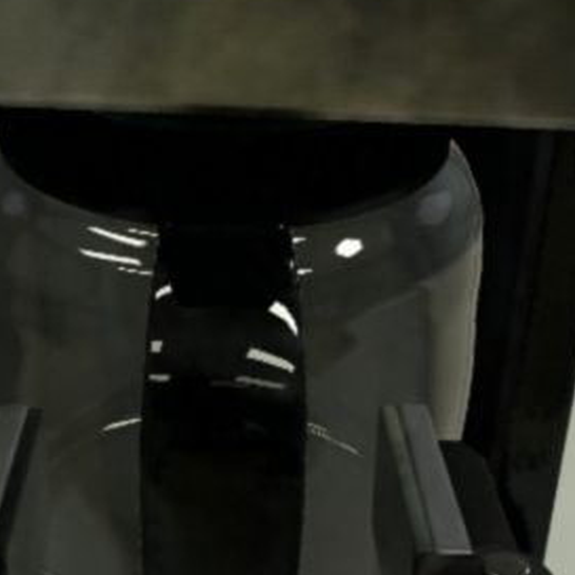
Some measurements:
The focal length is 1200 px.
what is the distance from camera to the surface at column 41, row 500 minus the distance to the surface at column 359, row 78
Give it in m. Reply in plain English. Roughly -0.059m.
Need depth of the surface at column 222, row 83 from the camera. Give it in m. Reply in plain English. 0.234m, roughly.
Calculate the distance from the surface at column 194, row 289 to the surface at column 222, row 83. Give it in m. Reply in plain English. My estimate is 0.041m.
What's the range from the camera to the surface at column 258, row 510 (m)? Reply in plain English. I'd say 0.233m.
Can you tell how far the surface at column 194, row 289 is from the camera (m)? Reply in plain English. 0.229m, roughly.
